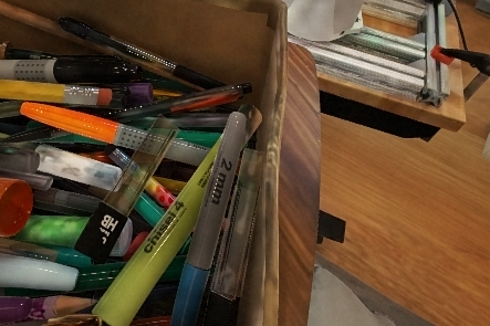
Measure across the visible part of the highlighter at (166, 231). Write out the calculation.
True size ≈ 1.6 cm
Opposite edges: (156, 224), (184, 243)
Size in the image = √((184 - 156)² + (243 - 224)²) = 34 px
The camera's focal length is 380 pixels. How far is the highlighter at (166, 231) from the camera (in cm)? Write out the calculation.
Depth = focal length × true size / size in the image = 380 × 1.6 / 34 = 17.9 cm
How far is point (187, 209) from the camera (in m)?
0.187
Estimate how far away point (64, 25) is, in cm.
23.2
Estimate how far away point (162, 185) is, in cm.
22.2
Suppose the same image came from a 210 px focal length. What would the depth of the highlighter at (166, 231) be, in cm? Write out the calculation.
Depth = focal length × true size / size in the image = 210 × 1.6 / 34 = 9.9 cm
